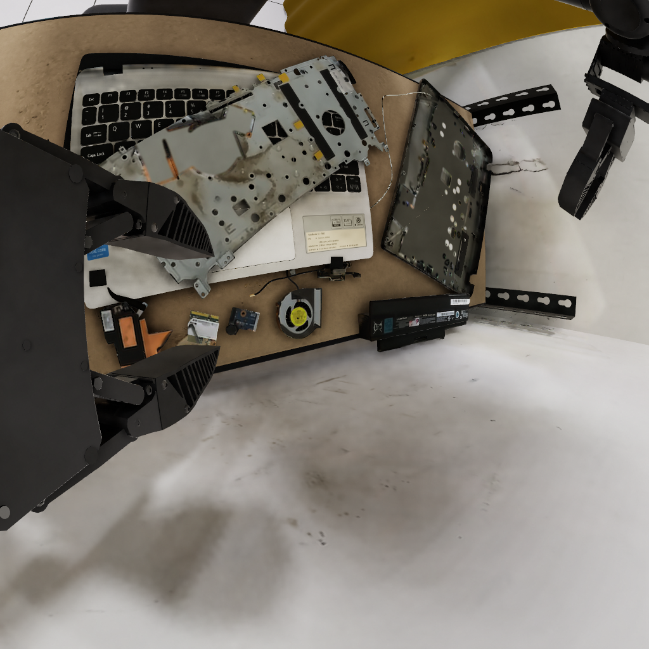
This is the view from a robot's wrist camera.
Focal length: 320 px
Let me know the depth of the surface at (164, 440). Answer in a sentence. The surface at (164, 440) appears at a camera distance of 0.199 meters.
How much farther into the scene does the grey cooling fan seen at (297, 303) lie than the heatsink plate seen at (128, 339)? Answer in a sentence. From the viewpoint, the grey cooling fan seen at (297, 303) is farther than the heatsink plate seen at (128, 339) by approximately 0.086 meters.
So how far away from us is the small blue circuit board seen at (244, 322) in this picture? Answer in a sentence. In camera coordinates, the small blue circuit board seen at (244, 322) has a depth of 0.280 meters.
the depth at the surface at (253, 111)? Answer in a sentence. The surface at (253, 111) sits 0.241 meters from the camera.
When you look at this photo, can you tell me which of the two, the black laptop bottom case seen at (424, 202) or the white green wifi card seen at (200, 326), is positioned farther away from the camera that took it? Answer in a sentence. Of the black laptop bottom case seen at (424, 202) and the white green wifi card seen at (200, 326), the more remote from the camera is the black laptop bottom case.
